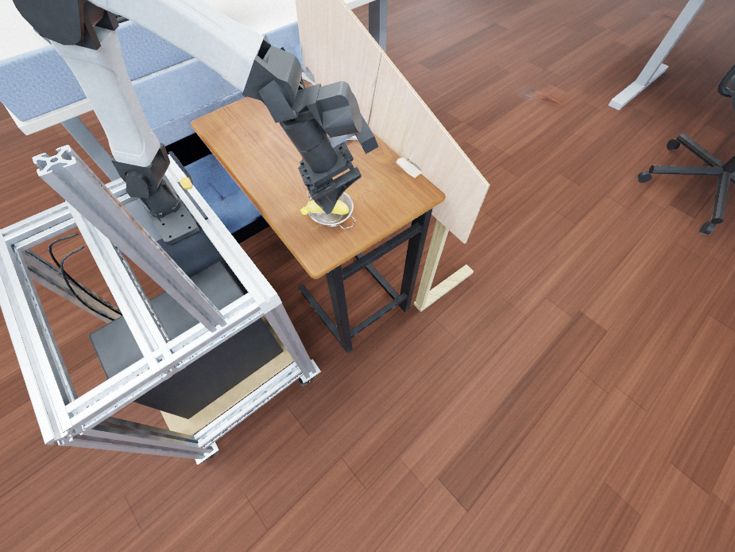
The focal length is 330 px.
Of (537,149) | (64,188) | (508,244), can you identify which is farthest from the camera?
(537,149)

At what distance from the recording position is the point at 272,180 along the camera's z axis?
809 millimetres

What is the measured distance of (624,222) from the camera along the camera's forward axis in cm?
153.7

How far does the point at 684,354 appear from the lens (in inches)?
47.31

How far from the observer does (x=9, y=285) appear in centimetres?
67.3

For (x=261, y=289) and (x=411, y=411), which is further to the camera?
(x=411, y=411)

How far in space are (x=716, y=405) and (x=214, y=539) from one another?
66.34 inches

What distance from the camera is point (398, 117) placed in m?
0.79

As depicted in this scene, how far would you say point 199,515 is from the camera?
969 millimetres

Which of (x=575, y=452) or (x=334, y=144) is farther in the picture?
(x=575, y=452)

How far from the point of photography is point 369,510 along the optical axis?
96.7 centimetres

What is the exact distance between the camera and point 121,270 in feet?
2.21

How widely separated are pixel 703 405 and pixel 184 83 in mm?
1900

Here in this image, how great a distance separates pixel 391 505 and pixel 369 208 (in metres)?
0.87

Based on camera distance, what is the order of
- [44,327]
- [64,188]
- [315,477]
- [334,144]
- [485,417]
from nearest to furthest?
[64,188], [334,144], [44,327], [315,477], [485,417]

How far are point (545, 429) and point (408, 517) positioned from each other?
0.53 m

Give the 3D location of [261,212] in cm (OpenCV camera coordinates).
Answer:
(-23.4, -14.0, 76.0)

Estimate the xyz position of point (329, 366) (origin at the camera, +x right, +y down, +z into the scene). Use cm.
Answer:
(-13.4, 32.7, 119.6)

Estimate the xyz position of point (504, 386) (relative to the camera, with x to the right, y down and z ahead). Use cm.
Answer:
(48.6, 39.3, 114.9)

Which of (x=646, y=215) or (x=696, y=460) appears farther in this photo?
(x=646, y=215)

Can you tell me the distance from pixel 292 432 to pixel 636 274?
1.52m

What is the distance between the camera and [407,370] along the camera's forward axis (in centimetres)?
118.5

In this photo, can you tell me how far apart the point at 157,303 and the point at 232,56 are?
0.56 m
